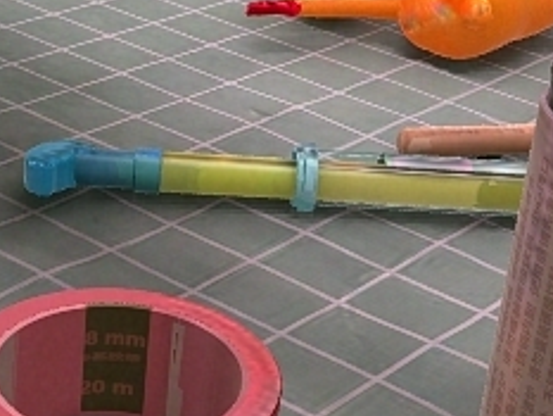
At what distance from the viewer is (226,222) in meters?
0.69

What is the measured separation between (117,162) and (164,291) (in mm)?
88

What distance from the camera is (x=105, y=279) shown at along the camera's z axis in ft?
2.05

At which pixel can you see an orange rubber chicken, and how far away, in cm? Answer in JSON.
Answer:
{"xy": [435, 10], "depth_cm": 88.1}

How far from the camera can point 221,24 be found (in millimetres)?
929

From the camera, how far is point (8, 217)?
0.67 metres

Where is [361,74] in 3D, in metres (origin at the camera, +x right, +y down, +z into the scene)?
(0.050, -0.077, 0.873)

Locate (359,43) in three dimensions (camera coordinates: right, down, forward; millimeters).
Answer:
(51, -100, 922)

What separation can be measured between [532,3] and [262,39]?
6.48 inches

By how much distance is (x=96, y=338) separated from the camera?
0.52 m

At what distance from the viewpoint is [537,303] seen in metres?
0.47

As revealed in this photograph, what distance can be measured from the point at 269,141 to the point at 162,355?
265mm

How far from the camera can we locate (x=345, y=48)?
91.1cm

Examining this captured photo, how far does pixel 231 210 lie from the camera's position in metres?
0.70
